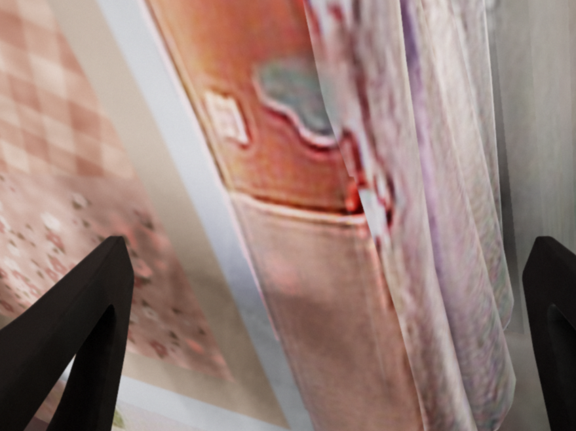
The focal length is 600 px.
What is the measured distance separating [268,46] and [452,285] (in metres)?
0.07

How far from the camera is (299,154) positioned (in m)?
0.11

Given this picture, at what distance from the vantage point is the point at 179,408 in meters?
0.21

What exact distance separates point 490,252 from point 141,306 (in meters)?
0.12

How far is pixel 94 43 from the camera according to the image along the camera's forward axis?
12.0cm

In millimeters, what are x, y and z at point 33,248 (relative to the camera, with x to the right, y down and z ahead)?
(-84, 11, 200)

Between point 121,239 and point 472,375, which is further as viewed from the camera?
point 472,375

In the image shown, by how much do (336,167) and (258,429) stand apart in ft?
0.35

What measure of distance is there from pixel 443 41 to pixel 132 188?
9.5 cm

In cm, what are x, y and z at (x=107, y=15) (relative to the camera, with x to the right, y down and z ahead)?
(-3.4, -3.7, 11.3)

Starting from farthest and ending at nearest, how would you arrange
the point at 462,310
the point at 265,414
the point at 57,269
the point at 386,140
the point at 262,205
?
the point at 57,269 > the point at 265,414 > the point at 462,310 > the point at 262,205 > the point at 386,140

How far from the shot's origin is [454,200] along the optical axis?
13.3 centimetres

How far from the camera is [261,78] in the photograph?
10.4 cm

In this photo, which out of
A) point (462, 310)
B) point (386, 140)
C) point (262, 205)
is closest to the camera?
point (386, 140)

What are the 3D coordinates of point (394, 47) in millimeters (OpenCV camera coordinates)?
(17, -28, 98)

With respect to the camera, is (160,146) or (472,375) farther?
(472,375)

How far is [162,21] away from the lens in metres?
0.11

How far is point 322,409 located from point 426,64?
91mm

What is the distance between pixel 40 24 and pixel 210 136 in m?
0.04

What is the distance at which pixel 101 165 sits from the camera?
0.15m

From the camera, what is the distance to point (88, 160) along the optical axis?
150 millimetres

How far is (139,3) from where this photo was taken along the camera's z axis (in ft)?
0.35
